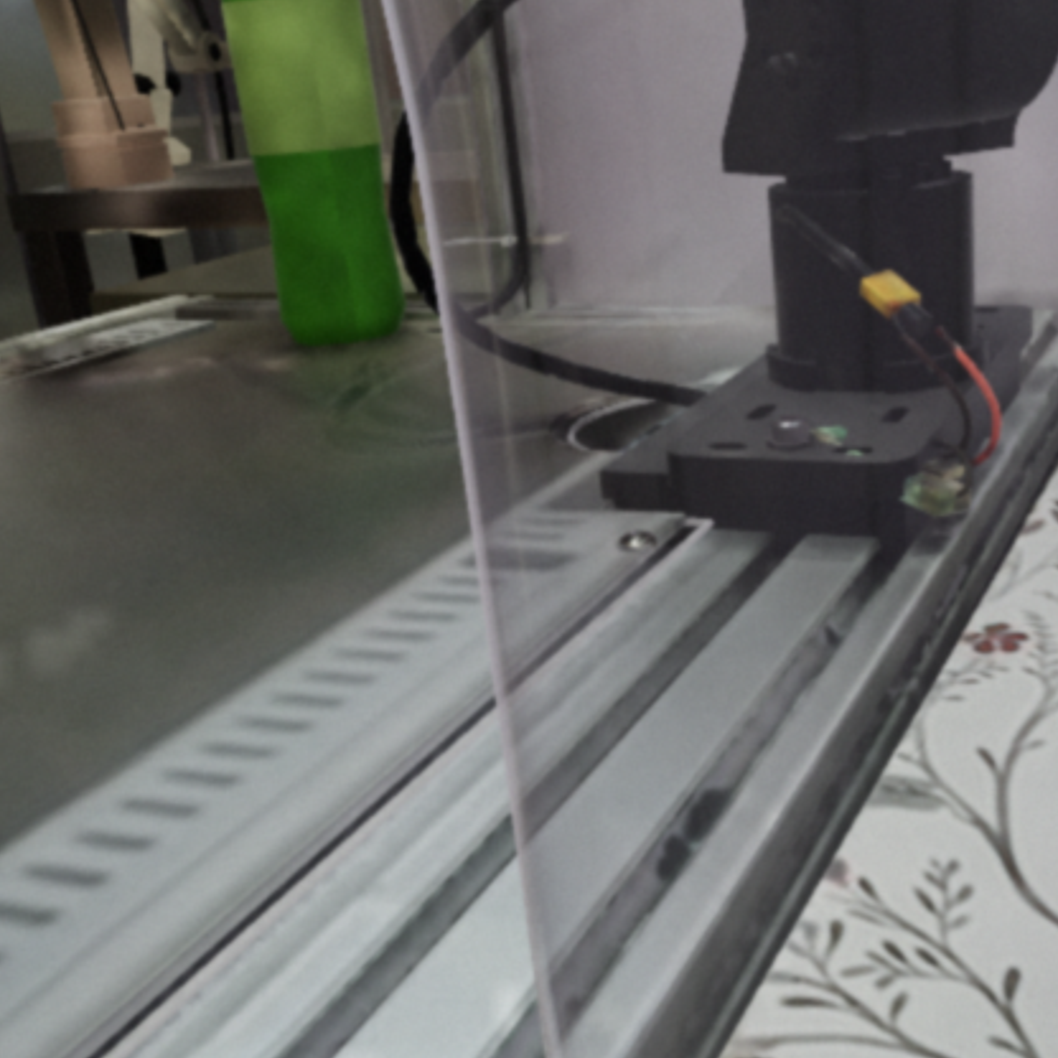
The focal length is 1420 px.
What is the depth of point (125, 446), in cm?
51.4
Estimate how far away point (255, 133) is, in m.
0.640
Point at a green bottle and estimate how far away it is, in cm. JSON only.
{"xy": [265, 6], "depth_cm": 61.4}
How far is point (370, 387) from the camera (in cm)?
57.8
